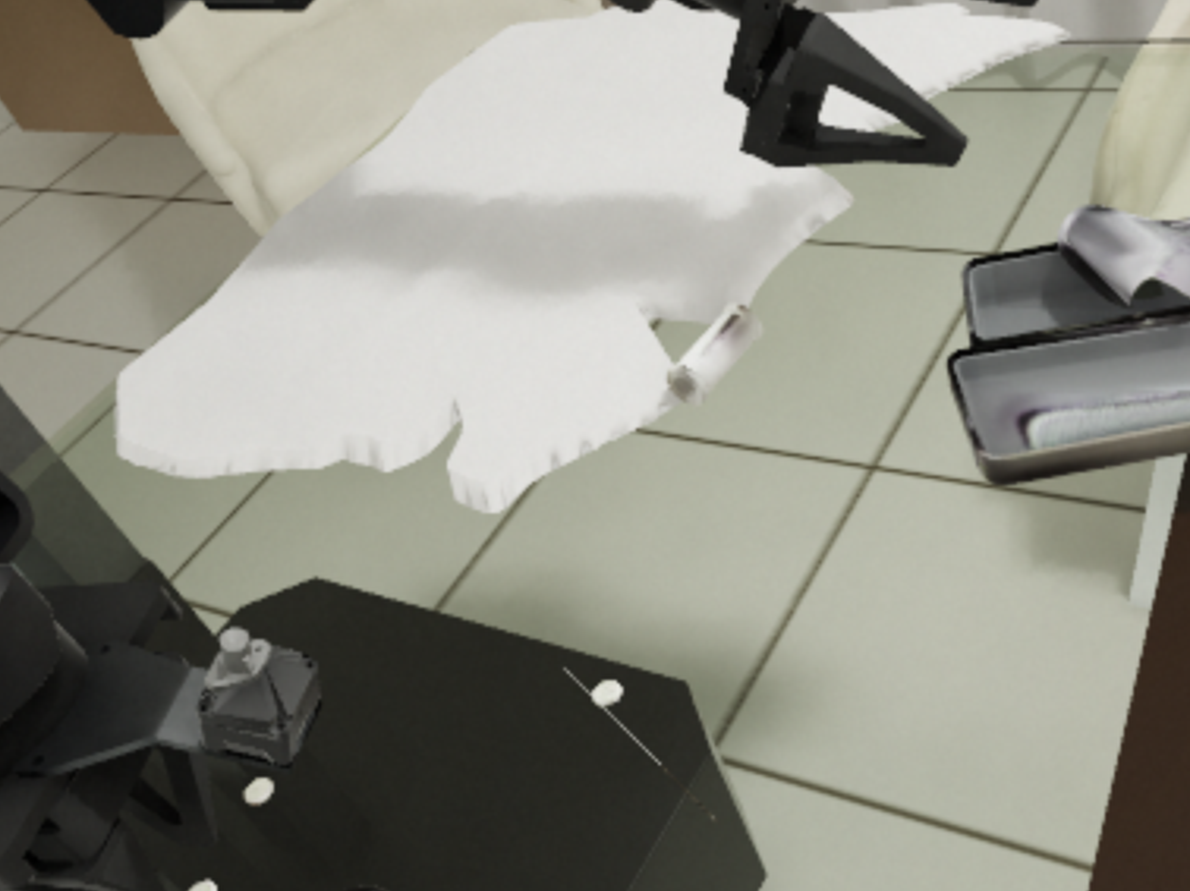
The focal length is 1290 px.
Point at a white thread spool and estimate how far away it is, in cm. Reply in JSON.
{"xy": [684, 379], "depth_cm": 58.9}
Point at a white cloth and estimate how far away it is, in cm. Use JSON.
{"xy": [543, 288], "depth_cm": 66.9}
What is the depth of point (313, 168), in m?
1.65
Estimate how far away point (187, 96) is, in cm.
170.4
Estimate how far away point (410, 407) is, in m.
0.63
